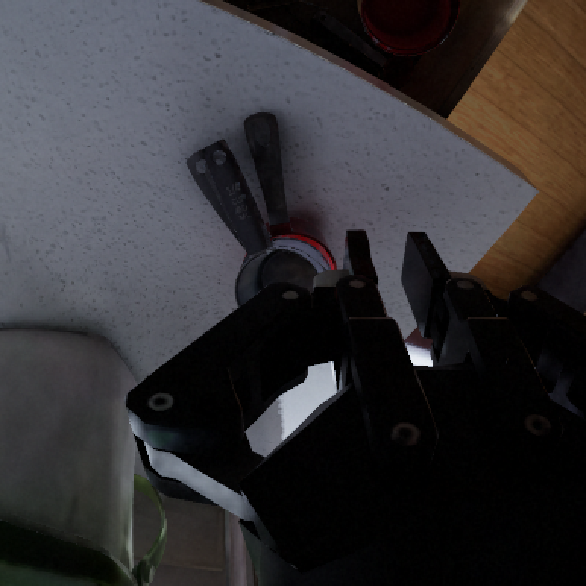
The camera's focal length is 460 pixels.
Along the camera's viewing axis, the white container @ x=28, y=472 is 26.1 cm out.
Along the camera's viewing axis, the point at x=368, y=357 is 9.4 cm out.
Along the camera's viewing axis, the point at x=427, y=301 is 14.1 cm out.
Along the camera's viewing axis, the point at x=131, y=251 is 32.8 cm out.
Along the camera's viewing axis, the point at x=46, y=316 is 36.9 cm out.
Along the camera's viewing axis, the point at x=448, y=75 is 33.7 cm out.
